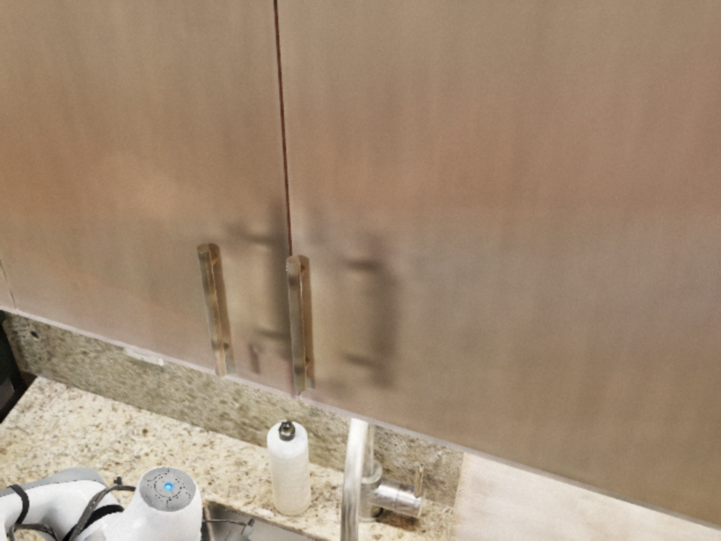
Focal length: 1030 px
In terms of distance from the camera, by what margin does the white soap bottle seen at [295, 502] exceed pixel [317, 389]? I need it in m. 0.566m
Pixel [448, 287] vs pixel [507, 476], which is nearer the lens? pixel [448, 287]
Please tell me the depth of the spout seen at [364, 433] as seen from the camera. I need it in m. 1.343m
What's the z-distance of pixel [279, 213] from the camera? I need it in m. 0.904m
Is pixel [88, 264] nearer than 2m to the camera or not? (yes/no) yes
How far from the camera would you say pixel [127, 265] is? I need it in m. 1.037m
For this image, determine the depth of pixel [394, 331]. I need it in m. 0.955m
